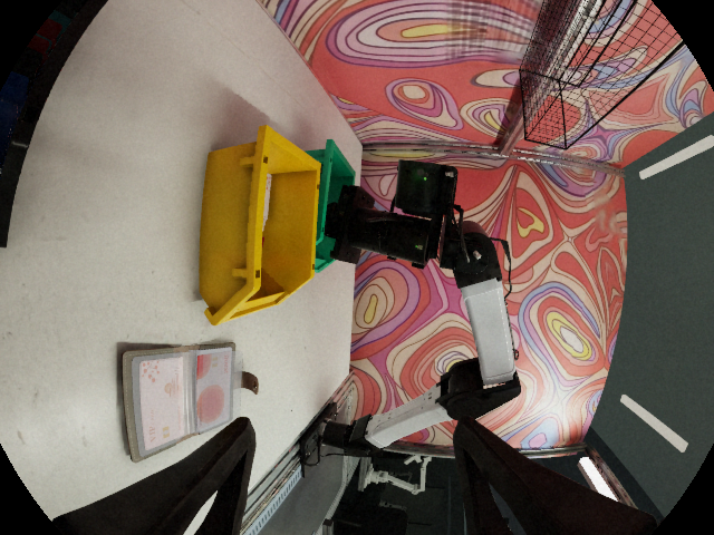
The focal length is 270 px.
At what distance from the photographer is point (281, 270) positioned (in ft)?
1.068

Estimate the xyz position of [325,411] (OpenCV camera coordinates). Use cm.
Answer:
(-7.7, 35.0, 59.9)

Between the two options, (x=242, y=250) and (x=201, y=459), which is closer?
(x=201, y=459)

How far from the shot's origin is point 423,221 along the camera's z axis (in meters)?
0.322

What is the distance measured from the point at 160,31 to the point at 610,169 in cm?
115.2

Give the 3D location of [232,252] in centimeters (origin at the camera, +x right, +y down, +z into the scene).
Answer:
(-11.0, -1.3, 22.5)

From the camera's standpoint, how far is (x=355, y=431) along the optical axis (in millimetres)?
518

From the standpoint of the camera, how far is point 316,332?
54.1 centimetres

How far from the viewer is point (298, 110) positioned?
0.392 m

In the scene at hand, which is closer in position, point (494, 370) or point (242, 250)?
point (242, 250)

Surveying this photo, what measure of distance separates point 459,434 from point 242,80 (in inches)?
14.75

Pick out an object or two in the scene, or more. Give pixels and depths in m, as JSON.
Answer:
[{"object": "yellow bin", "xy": [237, 182], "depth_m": 0.221}, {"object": "grey card holder", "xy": [223, 371], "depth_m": 0.253}]

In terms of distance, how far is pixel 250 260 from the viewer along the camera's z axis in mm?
209

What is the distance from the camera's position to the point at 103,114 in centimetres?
11.4

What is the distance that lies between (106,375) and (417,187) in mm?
348

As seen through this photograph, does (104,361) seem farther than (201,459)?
Yes

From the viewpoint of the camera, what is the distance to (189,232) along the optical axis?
22.4cm

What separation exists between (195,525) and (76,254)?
0.327 meters
